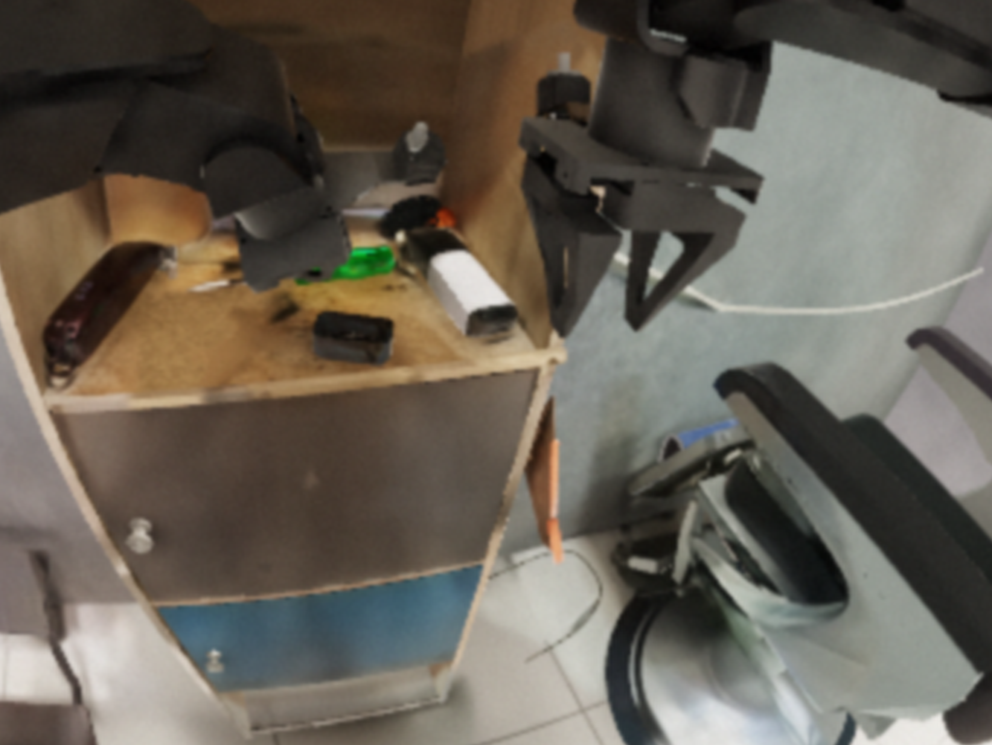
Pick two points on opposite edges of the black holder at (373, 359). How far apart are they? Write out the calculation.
Actual size ≈ 6.1 cm
Edges: (311, 333), (392, 343)
Size in the image = √((392 - 311)² + (343 - 333)²) = 82 px
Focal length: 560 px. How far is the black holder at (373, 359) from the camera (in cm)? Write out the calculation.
Distance from the camera = focal length · actual size / size in the image = 560 · 6.1 / 82 = 41.7 cm
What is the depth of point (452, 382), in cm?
40.4
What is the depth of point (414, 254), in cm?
50.4
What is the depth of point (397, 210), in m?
0.558
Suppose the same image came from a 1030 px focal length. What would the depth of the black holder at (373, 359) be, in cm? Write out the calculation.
Distance from the camera = focal length · actual size / size in the image = 1030 · 6.1 / 82 = 76.6 cm
